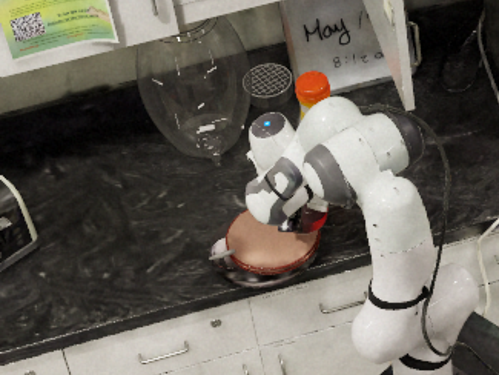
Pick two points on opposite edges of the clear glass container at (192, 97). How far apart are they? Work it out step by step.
Actual size ≈ 23.6 cm
Edge pixels: (147, 113), (251, 78)
Size in the image = √((251 - 147)² + (113 - 78)²) = 110 px
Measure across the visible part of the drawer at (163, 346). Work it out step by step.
Actual size ≈ 39.3 cm
Edge pixels: (70, 372), (253, 322)
Size in the image = √((253 - 70)² + (372 - 322)²) = 190 px
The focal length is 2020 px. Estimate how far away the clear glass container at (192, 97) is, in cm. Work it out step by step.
Depth = focal length × actual size / size in the image = 2020 × 23.6 / 110 = 433.4 cm
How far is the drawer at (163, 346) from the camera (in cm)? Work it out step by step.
Depth = focal length × actual size / size in the image = 2020 × 39.3 / 190 = 417.8 cm
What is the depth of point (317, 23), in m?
4.499
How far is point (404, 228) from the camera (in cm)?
347.3
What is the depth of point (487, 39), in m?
4.573
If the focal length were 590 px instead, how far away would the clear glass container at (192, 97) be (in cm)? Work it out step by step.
Depth = focal length × actual size / size in the image = 590 × 23.6 / 110 = 126.6 cm
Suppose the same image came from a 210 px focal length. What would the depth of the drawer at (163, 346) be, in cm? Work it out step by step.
Depth = focal length × actual size / size in the image = 210 × 39.3 / 190 = 43.4 cm
